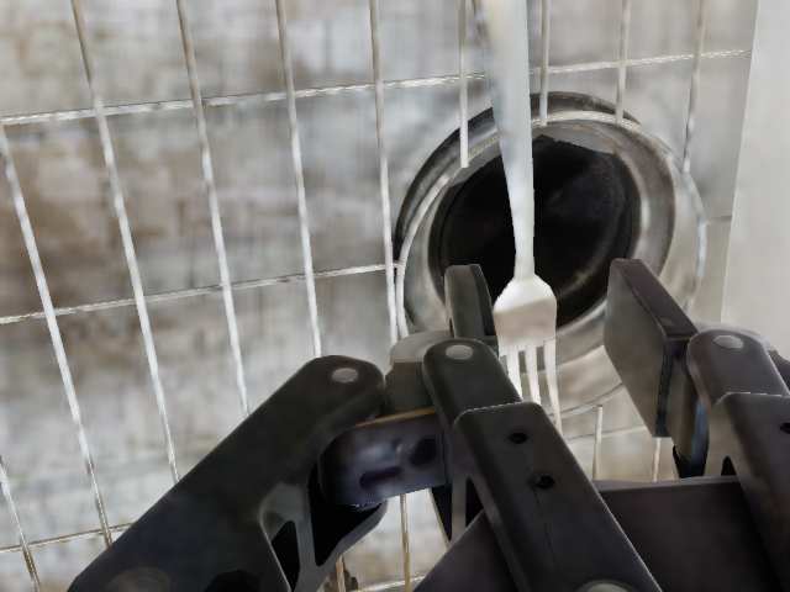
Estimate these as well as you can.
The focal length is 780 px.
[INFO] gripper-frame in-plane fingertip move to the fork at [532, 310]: right 2 centimeters / down 5 centimeters
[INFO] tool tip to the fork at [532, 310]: 10 centimeters
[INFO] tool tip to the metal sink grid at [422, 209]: 9 centimeters
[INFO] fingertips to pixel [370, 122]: left 4 centimeters / up 1 centimeter / forward 12 centimeters
